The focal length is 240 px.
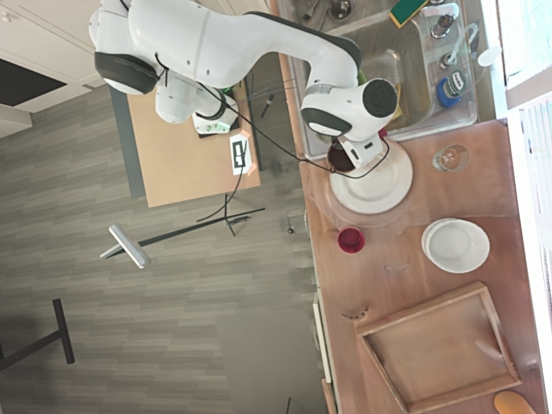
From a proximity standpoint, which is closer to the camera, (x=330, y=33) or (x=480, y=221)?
(x=480, y=221)

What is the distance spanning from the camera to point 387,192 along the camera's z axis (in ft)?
2.720

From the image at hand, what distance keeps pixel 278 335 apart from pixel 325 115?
1.937 meters

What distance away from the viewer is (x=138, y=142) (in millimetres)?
1220

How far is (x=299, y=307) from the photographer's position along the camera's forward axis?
1.900 meters

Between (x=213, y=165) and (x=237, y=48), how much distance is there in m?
0.783

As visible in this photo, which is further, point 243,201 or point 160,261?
point 160,261

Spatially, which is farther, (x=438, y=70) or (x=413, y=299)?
(x=413, y=299)

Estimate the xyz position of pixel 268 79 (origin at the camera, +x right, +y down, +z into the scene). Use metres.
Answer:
(-0.056, -0.953, 1.794)

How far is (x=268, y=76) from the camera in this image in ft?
5.880

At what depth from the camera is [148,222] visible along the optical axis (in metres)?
2.159

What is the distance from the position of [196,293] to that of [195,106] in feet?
5.781

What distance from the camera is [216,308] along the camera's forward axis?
2.075 metres

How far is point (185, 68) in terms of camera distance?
1.307ft

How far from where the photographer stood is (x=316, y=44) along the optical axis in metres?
0.458

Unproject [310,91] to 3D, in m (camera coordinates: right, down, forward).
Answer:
(0.068, -0.230, 0.478)

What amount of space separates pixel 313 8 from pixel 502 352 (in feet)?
4.788

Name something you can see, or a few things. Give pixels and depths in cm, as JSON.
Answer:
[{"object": "red cup", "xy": [353, 245], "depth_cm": 87.0}, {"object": "wooden tray", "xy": [437, 348], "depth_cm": 83.8}, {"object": "white bowl", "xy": [446, 246], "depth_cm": 77.2}, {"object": "dish soap bottle", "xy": [455, 86], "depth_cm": 67.2}, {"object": "faucet handle", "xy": [449, 11], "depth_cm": 66.1}, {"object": "clear drinking glass", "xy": [445, 156], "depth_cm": 74.0}]
